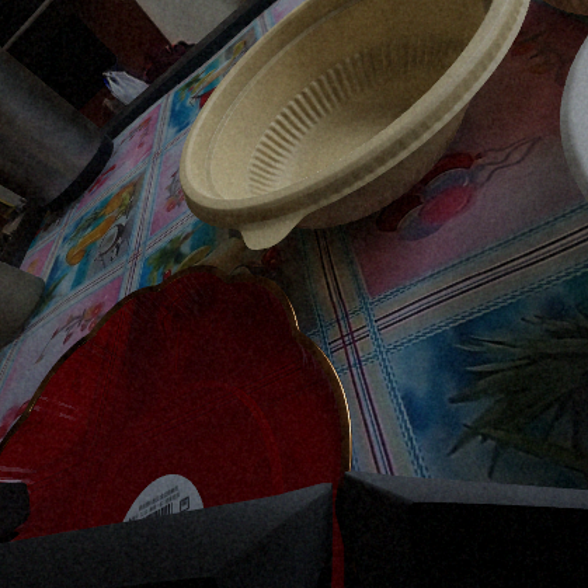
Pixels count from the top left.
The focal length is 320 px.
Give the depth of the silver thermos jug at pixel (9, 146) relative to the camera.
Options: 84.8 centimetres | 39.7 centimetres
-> 39.7 centimetres
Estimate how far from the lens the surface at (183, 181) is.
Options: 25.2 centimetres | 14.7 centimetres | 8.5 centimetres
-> 14.7 centimetres
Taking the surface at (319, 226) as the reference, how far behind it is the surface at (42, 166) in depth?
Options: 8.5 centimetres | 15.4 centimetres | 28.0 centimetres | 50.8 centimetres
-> 28.0 centimetres
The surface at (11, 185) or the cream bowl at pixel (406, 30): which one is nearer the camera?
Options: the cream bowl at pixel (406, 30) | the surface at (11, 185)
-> the cream bowl at pixel (406, 30)
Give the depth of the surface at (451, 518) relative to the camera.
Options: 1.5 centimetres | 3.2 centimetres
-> 3.2 centimetres
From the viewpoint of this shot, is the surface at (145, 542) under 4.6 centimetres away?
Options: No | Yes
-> Yes
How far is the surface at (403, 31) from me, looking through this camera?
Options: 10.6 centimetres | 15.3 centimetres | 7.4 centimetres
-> 15.3 centimetres
